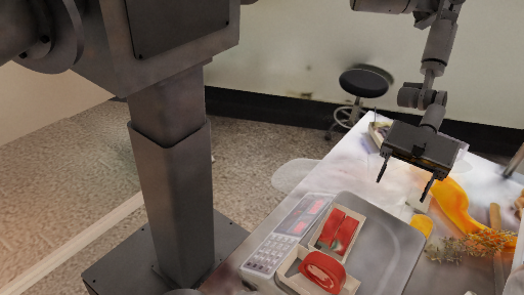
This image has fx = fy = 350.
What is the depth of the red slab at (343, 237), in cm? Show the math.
Physical size ~ 8.3 cm
Edges: (336, 252), (353, 218)
Apparent size = sqrt((353 - 336)**2 + (252 - 218)**2) = 38 px
Depth = focal length * physical size / apparent size = 350 * 8.3 / 38 = 76.4 cm
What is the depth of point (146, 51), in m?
0.601
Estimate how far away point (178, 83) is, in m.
0.728
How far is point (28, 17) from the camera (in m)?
0.439
